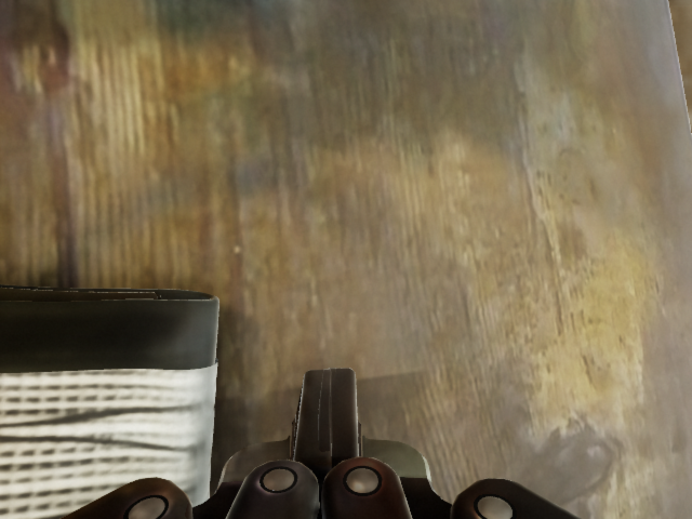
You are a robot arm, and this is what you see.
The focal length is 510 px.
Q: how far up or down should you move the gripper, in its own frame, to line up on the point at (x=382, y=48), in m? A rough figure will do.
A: 0.09 up
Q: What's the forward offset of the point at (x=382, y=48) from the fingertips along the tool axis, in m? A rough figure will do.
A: 0.07
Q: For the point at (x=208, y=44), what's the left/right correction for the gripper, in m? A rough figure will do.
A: 0.04 left
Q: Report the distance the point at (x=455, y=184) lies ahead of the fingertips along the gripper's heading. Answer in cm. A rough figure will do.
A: 7
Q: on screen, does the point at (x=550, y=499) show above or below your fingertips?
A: Below.
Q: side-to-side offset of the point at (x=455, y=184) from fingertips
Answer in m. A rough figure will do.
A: 0.04 right
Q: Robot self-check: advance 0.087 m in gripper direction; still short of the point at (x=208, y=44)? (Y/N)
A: N.
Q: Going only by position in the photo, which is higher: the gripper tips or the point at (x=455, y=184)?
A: The point at (x=455, y=184).
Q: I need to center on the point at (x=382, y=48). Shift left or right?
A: right
